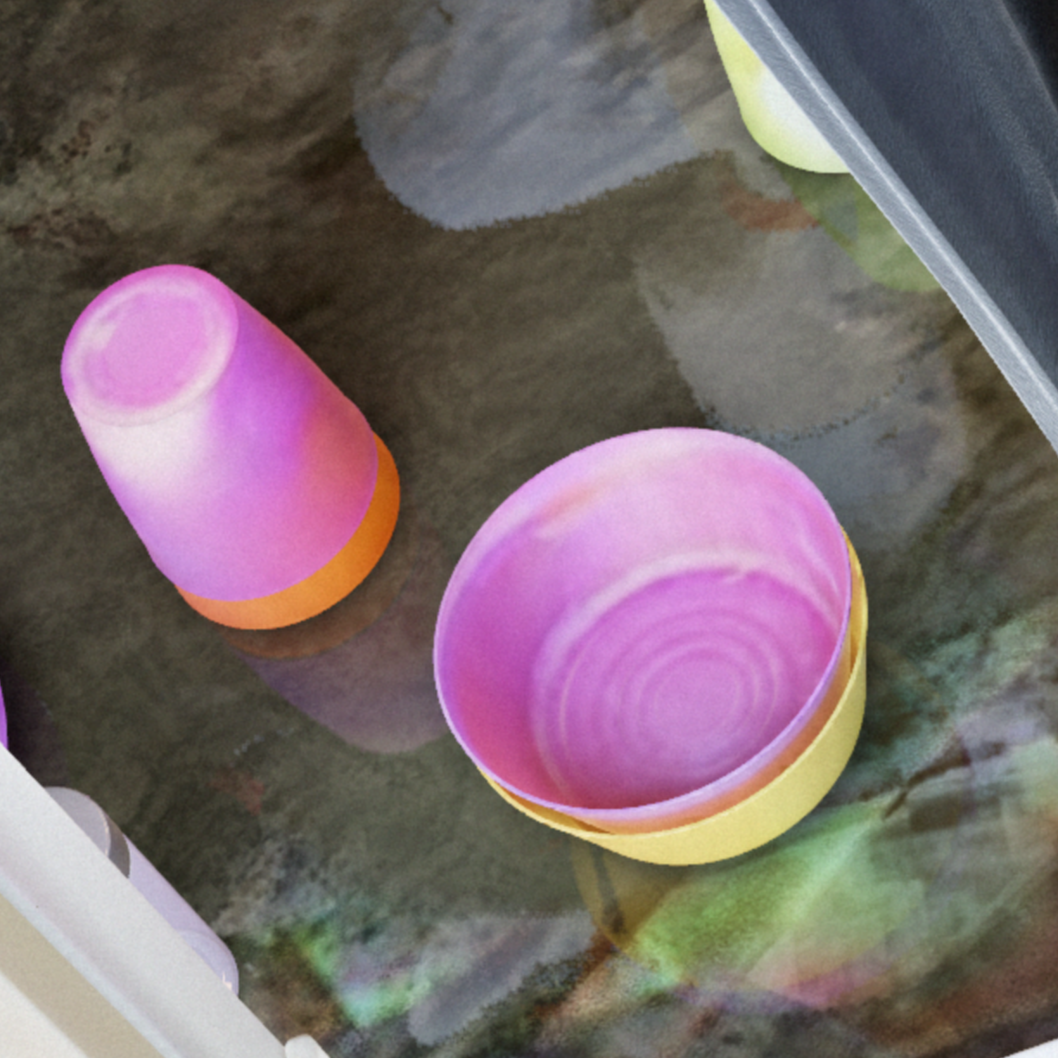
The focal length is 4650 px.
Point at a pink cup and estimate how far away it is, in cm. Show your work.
Pixel: (175, 407)
Opposite edges: (85, 309), (329, 561)
Span in pixels = √((329 − 85)² + (561 − 309)²) = 351 px
Actual span ≈ 10.3 cm
Depth = focal length × actual span ÷ span in pixels = 4650 × 10.3 ÷ 351 = 136.5 cm
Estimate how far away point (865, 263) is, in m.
1.367
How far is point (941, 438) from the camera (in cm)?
132.7
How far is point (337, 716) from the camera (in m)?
1.355
